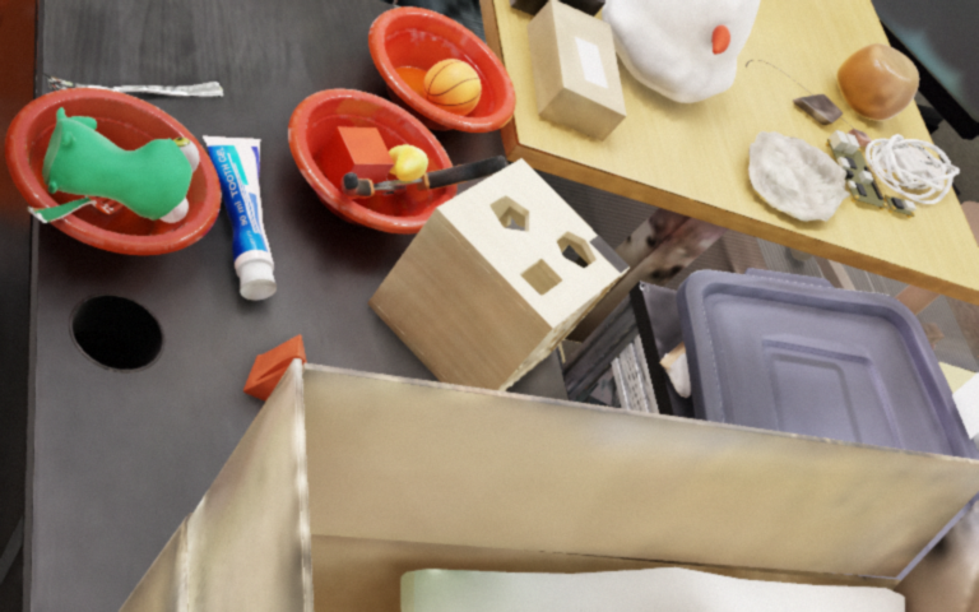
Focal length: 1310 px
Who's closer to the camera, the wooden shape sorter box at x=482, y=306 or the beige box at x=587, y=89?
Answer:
The wooden shape sorter box.
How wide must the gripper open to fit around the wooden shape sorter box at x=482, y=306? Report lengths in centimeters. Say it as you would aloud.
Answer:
Nineteen centimetres.
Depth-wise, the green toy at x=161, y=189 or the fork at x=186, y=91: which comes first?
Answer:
The green toy.
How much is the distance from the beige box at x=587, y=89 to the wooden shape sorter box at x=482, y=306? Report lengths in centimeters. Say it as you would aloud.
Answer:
Forty-four centimetres.
